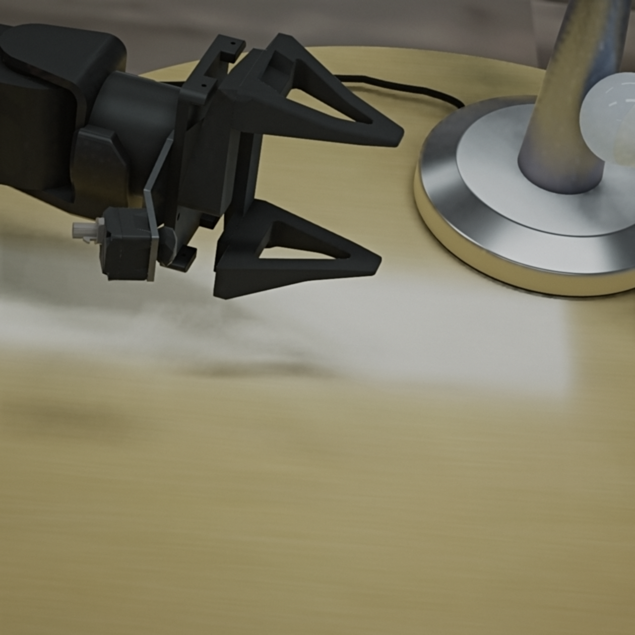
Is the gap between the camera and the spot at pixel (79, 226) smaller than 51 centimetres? No.
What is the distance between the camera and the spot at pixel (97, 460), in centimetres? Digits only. 120
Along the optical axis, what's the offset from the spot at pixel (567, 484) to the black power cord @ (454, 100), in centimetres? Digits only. 20
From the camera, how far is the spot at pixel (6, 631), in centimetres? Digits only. 112
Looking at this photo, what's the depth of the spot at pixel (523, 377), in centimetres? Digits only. 128
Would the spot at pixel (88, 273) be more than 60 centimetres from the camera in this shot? Yes.
